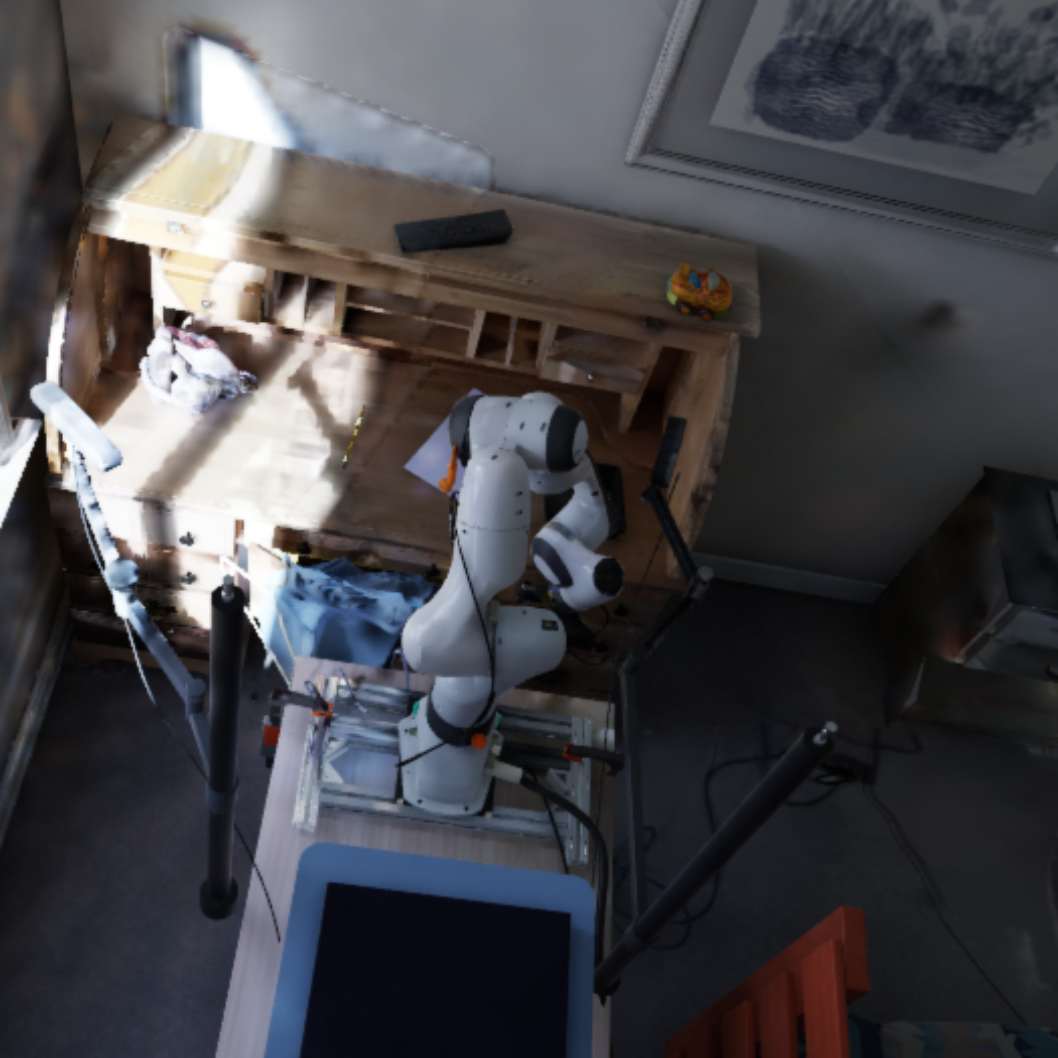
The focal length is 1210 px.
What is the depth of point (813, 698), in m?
3.278
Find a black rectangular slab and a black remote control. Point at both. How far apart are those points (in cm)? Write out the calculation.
Black rectangular slab: at (456, 968), depth ~ 170.1 cm
Black remote control: at (452, 228), depth ~ 224.5 cm
Offset in the image plane ~ 117.7 cm
Depth offset = 224.5 - 170.1 = 54.4 cm
Straight-line distance = sqrt(offset in the image plane**2 + depth offset**2) = sqrt(117.7**2 + 54.4**2) = 129.7 cm
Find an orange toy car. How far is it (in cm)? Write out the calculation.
Position in the image: (698, 287)
Opposite edges: (667, 282), (731, 301)
Apparent size = sqrt((731 - 667)**2 + (301 - 282)**2) = 67 px
Actual size ~ 12.5 cm
Distance = focal length * actual size / apparent size = 1210 * 12.5 / 67 = 225.7 cm
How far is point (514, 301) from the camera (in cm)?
227.6
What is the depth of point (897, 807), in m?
3.141
